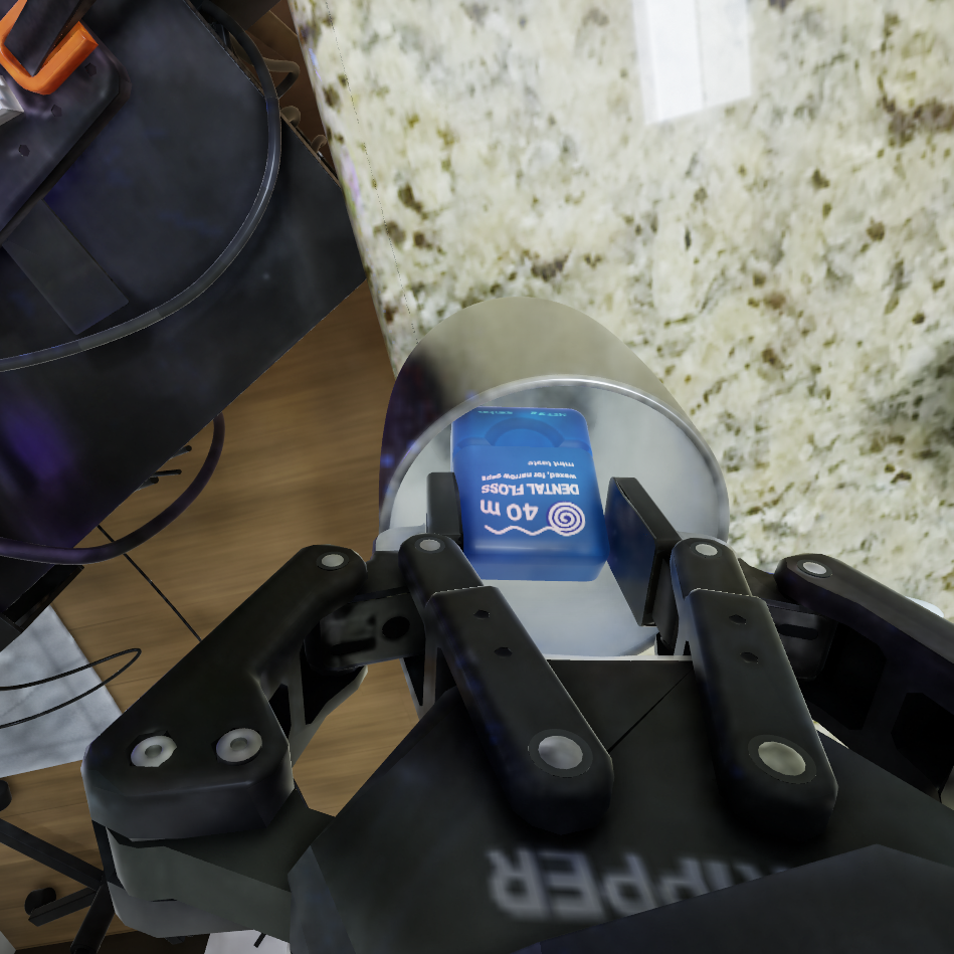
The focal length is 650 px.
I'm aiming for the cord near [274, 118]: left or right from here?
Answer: Left.
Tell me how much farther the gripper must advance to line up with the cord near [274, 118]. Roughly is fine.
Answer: 19 centimetres.
